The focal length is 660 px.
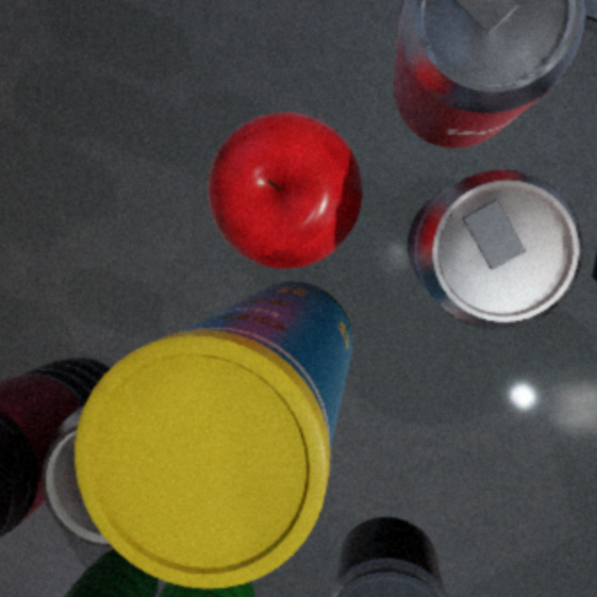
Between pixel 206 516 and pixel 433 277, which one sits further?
pixel 433 277

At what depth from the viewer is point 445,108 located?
0.247 meters

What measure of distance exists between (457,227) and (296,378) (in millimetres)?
104

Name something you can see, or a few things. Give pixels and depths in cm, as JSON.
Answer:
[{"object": "can", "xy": [491, 254], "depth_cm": 24.1}, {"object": "red apple", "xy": [293, 195], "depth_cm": 29.2}, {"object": "tea caddy", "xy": [232, 472], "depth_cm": 17.2}]

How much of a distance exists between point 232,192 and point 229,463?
15.2cm

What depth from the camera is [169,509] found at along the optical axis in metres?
0.175

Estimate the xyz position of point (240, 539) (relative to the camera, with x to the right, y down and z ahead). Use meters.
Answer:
(-0.015, 0.063, 0.173)

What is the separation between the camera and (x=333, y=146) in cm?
29.5

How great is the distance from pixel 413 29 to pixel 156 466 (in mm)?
169

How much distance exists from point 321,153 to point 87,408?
16.2 cm

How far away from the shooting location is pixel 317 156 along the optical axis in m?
0.288

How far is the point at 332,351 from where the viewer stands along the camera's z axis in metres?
0.249

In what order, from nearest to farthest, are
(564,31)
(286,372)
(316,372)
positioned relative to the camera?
(286,372)
(316,372)
(564,31)

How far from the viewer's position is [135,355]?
0.558 ft

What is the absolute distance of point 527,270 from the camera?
0.791 feet

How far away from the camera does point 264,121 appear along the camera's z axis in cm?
29.7

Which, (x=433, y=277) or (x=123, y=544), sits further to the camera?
(x=433, y=277)

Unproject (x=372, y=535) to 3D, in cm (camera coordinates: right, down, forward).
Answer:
(3.9, 12.4, 34.6)
